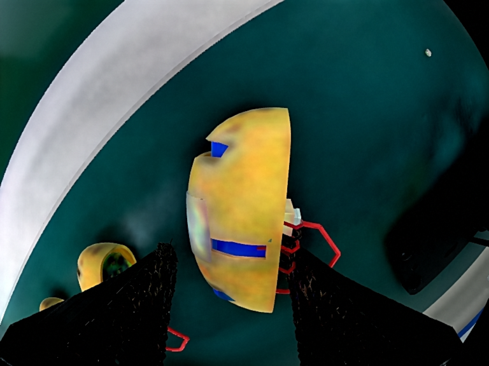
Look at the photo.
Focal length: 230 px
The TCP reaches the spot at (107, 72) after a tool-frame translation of 2.1 inches to the left, 3.2 inches up and 0.7 inches forward.
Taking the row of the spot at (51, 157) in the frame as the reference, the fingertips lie below it.
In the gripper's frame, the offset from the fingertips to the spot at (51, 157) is 3.7 inches to the left, 1.8 inches up and 0.5 inches forward.
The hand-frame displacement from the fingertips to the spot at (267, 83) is 0.6 inches to the right, 2.8 inches up and 0.8 inches forward.
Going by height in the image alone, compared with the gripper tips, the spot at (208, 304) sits lower.
